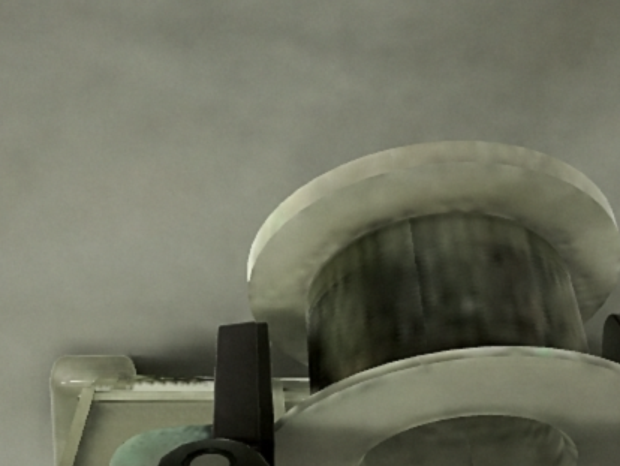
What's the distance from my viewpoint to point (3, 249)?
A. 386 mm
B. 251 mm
B. 251 mm
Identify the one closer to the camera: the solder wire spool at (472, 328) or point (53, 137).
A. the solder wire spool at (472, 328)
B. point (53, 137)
A. the solder wire spool at (472, 328)
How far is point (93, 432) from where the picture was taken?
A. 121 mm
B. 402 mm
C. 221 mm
C. 221 mm
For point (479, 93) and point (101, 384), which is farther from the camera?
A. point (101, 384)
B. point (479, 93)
A. point (101, 384)
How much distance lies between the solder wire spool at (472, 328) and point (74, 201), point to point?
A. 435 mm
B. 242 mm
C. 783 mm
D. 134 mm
D. 134 mm
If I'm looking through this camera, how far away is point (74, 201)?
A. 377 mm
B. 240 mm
B. 240 mm
